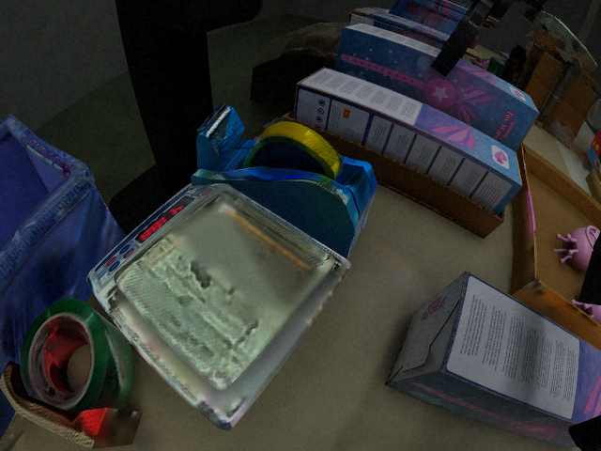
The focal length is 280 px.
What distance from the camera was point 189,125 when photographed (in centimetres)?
64.4

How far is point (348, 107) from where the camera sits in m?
0.323

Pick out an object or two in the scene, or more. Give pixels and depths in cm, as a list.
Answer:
- toy wand box [440,158]: 30.4 cm
- digital scale [211,259]: 20.3 cm
- big brown carton [569,110]: 55.4 cm
- green tape roll [110,351]: 16.8 cm

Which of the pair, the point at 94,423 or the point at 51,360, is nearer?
the point at 94,423

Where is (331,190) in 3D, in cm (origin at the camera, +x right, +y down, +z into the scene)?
(2.6, -2.9, 22.6)

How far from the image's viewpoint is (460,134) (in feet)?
0.994

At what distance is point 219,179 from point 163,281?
0.428ft

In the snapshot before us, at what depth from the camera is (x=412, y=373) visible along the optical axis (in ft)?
0.610

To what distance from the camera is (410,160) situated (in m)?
0.330

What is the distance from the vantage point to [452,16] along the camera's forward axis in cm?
74.6

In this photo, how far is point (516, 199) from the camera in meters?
0.379

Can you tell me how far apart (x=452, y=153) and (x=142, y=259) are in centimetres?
34.3

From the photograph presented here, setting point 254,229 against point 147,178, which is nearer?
point 254,229

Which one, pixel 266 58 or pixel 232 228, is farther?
pixel 266 58

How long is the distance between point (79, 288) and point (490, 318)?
1.377 ft

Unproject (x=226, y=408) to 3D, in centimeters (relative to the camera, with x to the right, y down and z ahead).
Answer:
(-5.0, 12.3, 15.3)

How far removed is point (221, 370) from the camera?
0.510 ft

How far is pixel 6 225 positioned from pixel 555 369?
2.924 ft
